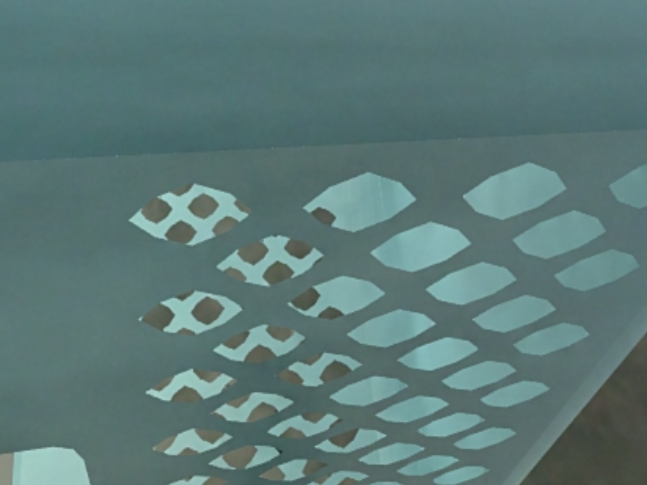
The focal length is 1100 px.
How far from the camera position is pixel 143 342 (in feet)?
0.286

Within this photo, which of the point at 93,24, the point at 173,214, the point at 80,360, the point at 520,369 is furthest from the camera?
the point at 173,214

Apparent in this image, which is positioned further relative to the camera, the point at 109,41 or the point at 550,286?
the point at 550,286

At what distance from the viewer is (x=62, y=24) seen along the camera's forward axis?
0.057 m

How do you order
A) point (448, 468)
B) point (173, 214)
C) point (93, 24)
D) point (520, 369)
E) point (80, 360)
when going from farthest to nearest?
point (173, 214) → point (448, 468) → point (520, 369) → point (80, 360) → point (93, 24)

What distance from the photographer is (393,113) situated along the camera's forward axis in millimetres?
66

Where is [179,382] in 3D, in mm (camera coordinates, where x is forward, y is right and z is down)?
(249, -32, 31)

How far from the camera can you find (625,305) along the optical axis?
3.98 inches

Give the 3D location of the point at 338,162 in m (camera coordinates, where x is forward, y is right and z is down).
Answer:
(0.069, 0.001, -0.005)

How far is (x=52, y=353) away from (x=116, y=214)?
0.068 ft

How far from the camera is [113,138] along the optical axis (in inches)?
2.47

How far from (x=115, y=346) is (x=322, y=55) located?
0.035 m

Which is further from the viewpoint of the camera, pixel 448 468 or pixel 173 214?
pixel 173 214

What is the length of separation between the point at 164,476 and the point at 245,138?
6.2 centimetres

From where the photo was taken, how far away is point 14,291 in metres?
0.076

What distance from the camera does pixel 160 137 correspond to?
64 millimetres

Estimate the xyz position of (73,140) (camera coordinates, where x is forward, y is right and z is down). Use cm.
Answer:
(6.2, -1.4, -0.6)

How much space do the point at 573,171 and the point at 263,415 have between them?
0.230 meters

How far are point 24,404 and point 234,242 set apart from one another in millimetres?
29

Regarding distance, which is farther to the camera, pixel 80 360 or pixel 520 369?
pixel 520 369

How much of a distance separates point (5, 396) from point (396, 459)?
0.161 meters

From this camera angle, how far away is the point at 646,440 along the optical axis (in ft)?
0.934

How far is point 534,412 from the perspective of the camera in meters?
0.124
